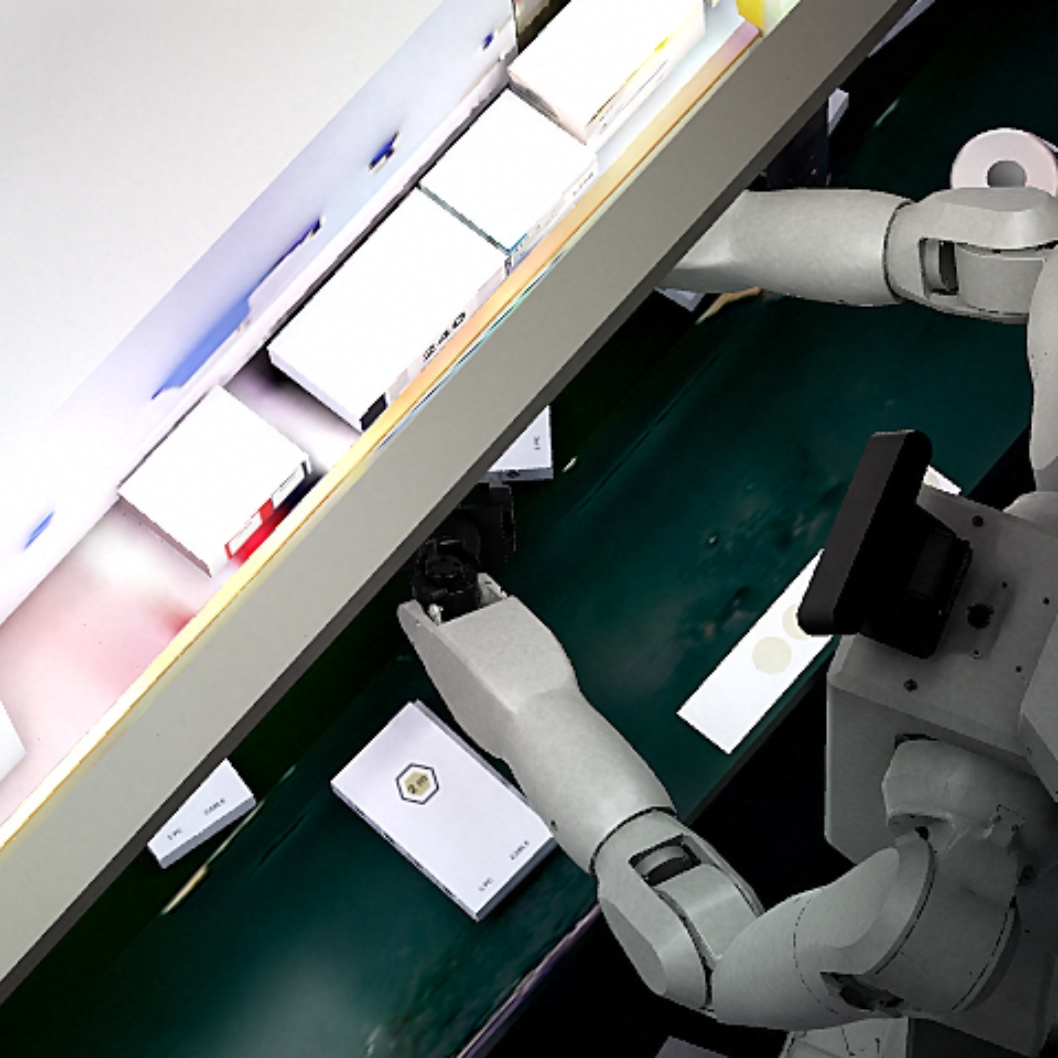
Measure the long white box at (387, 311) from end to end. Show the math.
Real size: about 20.2 cm
Edges: (311, 394), (465, 227)
Size in pixels = sqrt((465 - 311)^2 + (394 - 227)^2) = 227 px
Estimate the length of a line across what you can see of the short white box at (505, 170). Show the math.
Real size: about 11.2 cm
Edges: (465, 132), (557, 218)
Size in pixels = sqrt((557 - 465)^2 + (218 - 132)^2) = 126 px
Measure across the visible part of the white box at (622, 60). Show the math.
Real size: about 11.3 cm
Edges: (564, 6), (654, 90)
Size in pixels = sqrt((654 - 564)^2 + (90 - 6)^2) = 123 px
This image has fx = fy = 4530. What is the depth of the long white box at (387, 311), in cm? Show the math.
Distance from the camera = focal length * real size / size in pixels = 4530 * 20.2 / 227 = 403.1 cm
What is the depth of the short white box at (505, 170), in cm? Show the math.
Distance from the camera = focal length * real size / size in pixels = 4530 * 11.2 / 126 = 402.7 cm
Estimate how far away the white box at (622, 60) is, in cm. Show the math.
Distance from the camera = focal length * real size / size in pixels = 4530 * 11.3 / 123 = 416.2 cm
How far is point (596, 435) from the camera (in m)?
4.45
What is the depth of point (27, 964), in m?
3.39
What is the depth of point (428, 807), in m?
4.26
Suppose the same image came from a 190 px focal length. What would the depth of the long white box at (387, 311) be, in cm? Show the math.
Distance from the camera = focal length * real size / size in pixels = 190 * 20.2 / 227 = 16.9 cm
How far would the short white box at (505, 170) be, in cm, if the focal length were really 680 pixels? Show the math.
Distance from the camera = focal length * real size / size in pixels = 680 * 11.2 / 126 = 60.4 cm
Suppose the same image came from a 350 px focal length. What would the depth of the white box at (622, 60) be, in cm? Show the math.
Distance from the camera = focal length * real size / size in pixels = 350 * 11.3 / 123 = 32.2 cm
